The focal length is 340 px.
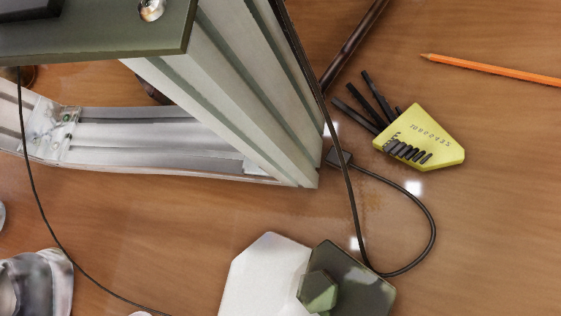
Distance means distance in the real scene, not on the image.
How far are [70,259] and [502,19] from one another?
51.1 centimetres

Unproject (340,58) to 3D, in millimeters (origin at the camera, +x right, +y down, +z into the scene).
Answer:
(68, -115, 392)

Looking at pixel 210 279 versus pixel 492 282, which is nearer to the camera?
pixel 492 282

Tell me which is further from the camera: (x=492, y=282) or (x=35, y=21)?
(x=492, y=282)

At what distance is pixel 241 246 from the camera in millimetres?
386

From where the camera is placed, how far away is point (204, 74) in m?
0.16

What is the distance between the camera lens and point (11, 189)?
53.4cm

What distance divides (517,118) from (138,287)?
0.46m

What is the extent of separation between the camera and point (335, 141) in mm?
279

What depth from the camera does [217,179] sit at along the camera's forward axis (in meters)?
0.42

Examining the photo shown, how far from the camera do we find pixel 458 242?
1.049ft

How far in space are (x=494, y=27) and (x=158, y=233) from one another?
454 mm

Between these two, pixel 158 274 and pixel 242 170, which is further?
pixel 158 274

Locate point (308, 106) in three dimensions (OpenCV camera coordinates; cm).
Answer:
(2.7, -5.0, 32.9)

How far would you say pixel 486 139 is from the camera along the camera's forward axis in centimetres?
33.9

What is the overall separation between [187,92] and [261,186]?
0.23m

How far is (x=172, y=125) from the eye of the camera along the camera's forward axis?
0.42 meters
